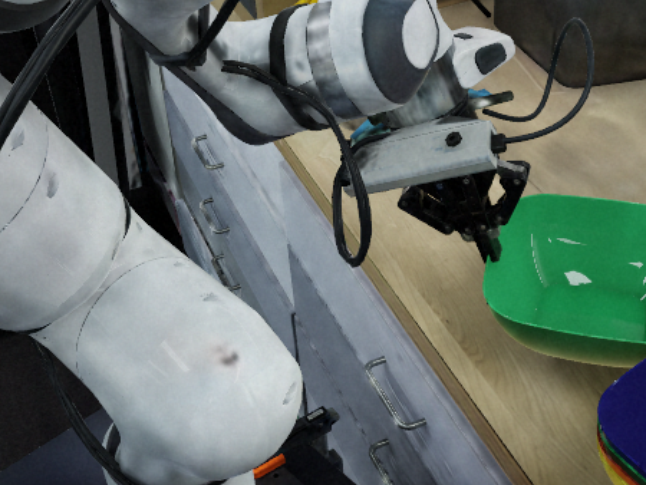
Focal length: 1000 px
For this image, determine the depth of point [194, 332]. About 0.602 metres.
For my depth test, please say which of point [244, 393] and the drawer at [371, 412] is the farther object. The drawer at [371, 412].
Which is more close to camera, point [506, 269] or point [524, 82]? Point [506, 269].
